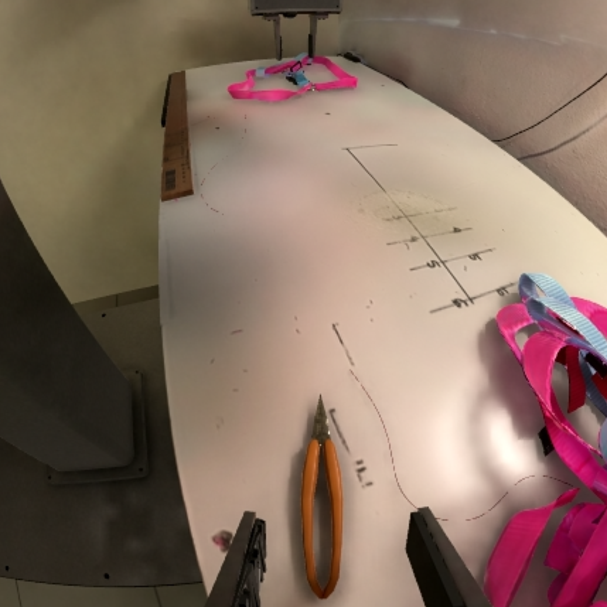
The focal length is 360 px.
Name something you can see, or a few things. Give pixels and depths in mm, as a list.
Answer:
- wooden ruler (174, 137): 407 mm
- small orange handled scissors (310, 467): 156 mm

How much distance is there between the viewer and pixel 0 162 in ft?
2.360

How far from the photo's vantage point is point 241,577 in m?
0.075

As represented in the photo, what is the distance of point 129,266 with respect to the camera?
3.810 ft

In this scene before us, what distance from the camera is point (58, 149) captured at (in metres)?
0.773

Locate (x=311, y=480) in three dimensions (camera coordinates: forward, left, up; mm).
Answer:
(152, -4, -83)

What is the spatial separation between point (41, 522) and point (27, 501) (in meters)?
0.047

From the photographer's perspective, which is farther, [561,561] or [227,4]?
[227,4]

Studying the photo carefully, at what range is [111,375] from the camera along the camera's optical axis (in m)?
0.456

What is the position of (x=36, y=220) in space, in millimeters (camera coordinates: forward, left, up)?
(902, 868, 257)

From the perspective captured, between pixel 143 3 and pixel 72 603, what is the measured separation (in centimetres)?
150.6

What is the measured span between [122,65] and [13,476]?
36.50 inches

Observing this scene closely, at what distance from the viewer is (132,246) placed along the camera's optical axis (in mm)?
1104

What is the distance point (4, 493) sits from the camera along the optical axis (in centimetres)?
39.2

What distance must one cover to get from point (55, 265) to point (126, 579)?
3.546 feet

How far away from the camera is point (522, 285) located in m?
0.225

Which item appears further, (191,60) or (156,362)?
(191,60)
